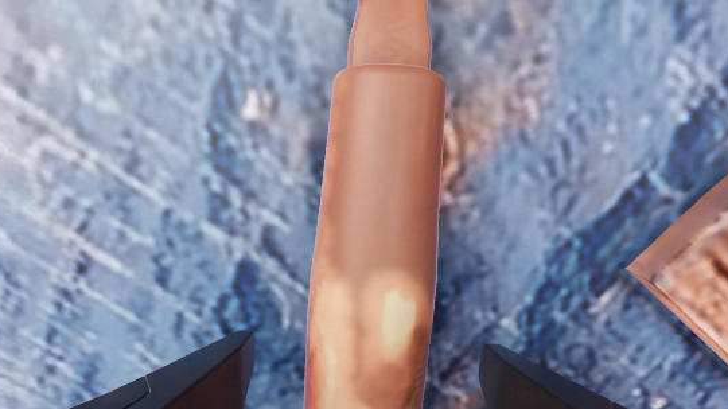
How much distance separates the camera from the spot at (700, 303) (centimeters)? Round it. Just the number.
12
What two moves in the plane perpendicular to the gripper's axis would put the TCP in line with the spot at (700, 303) (centimeters)? Round it.
right 10 / up 1
